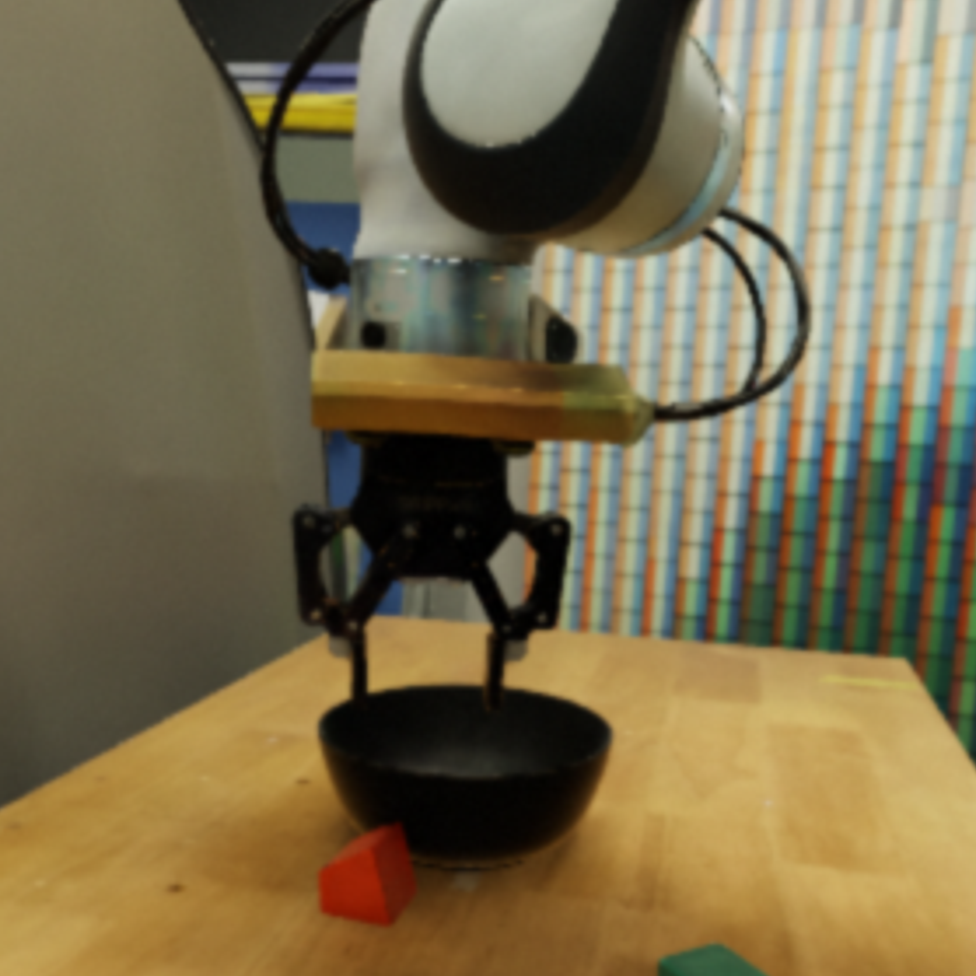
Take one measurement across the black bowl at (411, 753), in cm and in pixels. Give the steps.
Physical span ≈ 15.0 cm
Opposite edges: (328, 776), (605, 776)
Span in the image = 605 − 328 = 277 px
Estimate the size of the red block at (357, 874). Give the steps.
Physical span ≈ 4.9 cm
Opposite edges: (319, 874), (411, 874)
Span in the image = 411 − 319 = 92 px
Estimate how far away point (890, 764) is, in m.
0.742
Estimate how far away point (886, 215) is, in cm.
116.6
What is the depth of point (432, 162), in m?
0.366
